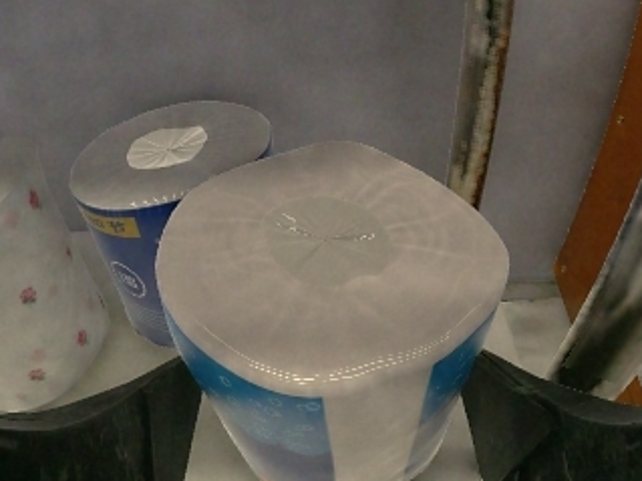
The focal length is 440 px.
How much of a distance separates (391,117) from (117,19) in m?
0.183

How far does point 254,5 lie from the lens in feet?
0.730

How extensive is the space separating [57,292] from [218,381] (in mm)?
141

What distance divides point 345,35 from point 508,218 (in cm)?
19.2

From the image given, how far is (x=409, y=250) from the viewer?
12.6 centimetres

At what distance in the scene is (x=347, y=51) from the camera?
0.242 metres

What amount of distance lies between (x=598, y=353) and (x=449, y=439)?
0.114m

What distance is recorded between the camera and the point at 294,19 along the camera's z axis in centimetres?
22.9

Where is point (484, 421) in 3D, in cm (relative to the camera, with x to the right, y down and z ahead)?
(4.6, 5.2, 11.3)

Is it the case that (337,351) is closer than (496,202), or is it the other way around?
(337,351)

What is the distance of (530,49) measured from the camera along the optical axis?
0.234 m

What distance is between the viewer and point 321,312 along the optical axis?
0.361 ft

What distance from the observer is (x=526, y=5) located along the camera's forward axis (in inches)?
8.46

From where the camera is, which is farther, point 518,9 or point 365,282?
point 518,9

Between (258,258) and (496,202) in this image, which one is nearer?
(258,258)

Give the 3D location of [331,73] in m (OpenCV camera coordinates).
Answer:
(0.006, -0.100, 0.252)

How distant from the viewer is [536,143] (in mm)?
280
